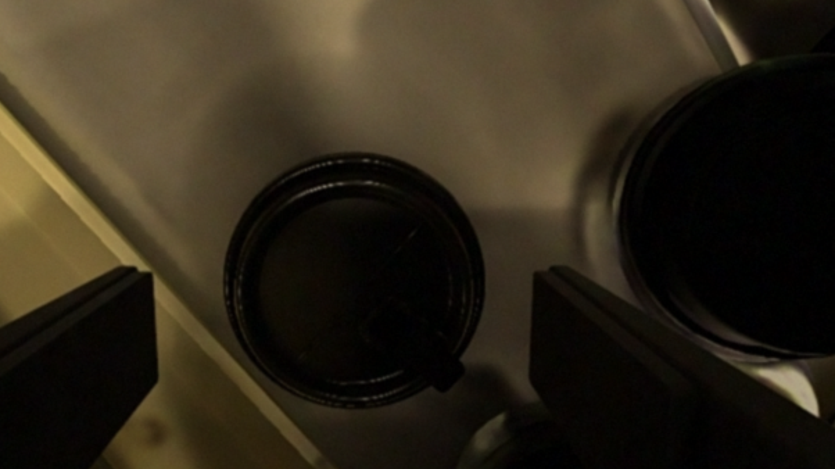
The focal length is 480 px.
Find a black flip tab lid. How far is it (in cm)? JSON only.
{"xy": [322, 308], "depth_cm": 15.7}
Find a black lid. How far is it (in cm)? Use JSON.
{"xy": [794, 139], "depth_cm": 12.3}
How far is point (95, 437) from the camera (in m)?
0.070
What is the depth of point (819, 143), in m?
0.122
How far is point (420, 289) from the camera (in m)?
0.156
